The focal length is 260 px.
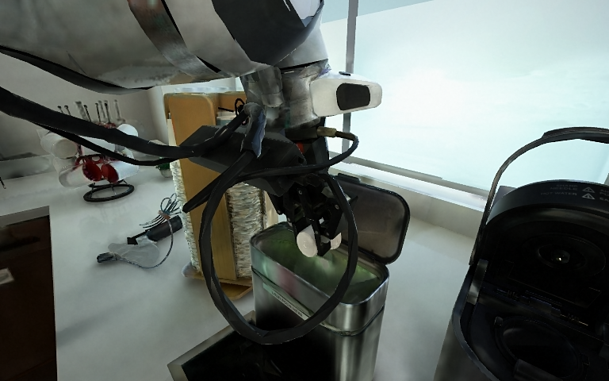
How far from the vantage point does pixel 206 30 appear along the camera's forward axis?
126mm

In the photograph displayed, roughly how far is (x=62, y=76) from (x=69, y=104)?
1.909 m

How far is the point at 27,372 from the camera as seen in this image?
1.338 metres

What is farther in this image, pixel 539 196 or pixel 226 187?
pixel 539 196

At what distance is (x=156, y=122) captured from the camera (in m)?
1.818

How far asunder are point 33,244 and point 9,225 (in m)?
0.120

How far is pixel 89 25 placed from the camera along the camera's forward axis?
0.138 m

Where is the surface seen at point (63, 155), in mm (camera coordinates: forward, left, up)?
(999, 915, 131)

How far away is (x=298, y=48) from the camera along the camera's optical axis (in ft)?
0.679

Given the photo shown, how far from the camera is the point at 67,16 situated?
13.9cm

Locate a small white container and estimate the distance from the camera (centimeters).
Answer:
[308, 244], 34.5 centimeters

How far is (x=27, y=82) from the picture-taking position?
1427mm

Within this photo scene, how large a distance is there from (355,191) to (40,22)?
39.5 centimetres

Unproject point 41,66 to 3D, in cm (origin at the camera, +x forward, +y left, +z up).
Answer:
(16.3, 16.3, 7.7)

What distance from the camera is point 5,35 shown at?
0.439 ft

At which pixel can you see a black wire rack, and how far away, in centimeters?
(105, 186), 120.2 centimeters

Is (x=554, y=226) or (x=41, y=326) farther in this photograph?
(x=41, y=326)

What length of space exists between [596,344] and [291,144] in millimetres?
288

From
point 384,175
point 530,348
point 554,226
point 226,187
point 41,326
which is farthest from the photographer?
point 41,326

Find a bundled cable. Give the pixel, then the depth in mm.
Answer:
[139, 252], 797 mm
